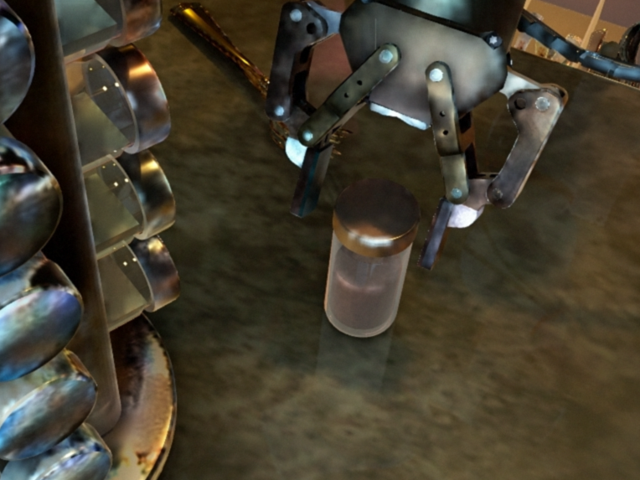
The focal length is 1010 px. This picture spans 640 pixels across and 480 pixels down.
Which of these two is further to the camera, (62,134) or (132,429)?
(132,429)

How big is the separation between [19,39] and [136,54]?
149 mm

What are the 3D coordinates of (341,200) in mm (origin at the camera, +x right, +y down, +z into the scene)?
(11, -20, 516)

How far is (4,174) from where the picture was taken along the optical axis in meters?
0.289

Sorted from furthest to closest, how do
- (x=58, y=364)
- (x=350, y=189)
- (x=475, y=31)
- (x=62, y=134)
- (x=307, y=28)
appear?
(x=350, y=189), (x=307, y=28), (x=475, y=31), (x=58, y=364), (x=62, y=134)

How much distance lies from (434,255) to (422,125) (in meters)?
0.064

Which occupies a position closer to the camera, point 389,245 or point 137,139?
point 137,139

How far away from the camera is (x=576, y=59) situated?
504mm

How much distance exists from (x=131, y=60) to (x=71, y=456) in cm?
16.5

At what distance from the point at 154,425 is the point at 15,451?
122 mm

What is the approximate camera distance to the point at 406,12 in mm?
466

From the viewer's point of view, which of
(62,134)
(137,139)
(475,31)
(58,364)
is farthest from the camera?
(475,31)

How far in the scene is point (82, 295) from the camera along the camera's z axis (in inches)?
16.18

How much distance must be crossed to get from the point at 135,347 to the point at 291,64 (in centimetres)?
17.1

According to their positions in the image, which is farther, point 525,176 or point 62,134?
point 525,176

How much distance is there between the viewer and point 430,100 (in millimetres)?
467

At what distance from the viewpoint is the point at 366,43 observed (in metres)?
0.477

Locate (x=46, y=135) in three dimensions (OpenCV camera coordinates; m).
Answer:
(-0.092, -0.035, 0.339)

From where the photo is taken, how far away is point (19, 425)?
380 mm

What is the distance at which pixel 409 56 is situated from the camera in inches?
18.55

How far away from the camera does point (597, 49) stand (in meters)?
0.949

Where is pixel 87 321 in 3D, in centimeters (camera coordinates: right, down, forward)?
(-9.8, 3.4, 42.5)

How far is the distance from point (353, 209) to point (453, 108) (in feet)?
0.260
